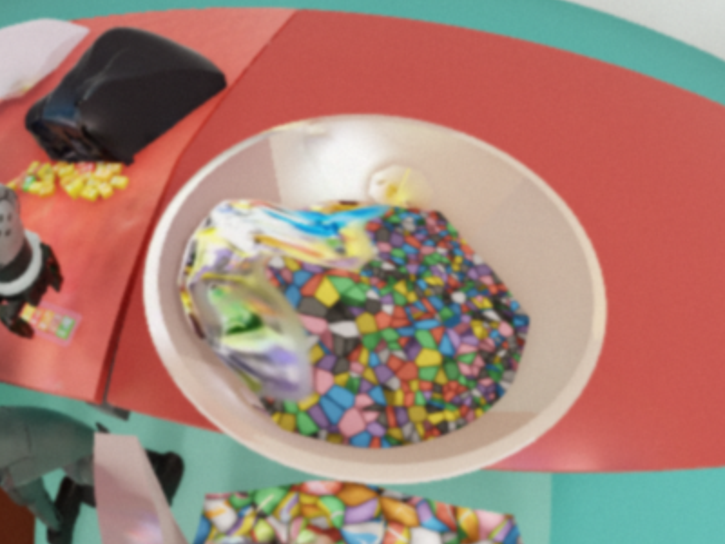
From the lens, the off-white tub at (x=323, y=165) is about 49.9 cm away.
From where the picture was taken, the point at (x=450, y=468) is about 27.7 cm away.
In this image, the depth of the point at (x=548, y=359) is roughly 35.9 cm.
The off-white tub at (x=323, y=165) lies at a distance from the point at (x=450, y=468) of about 35.0 cm.
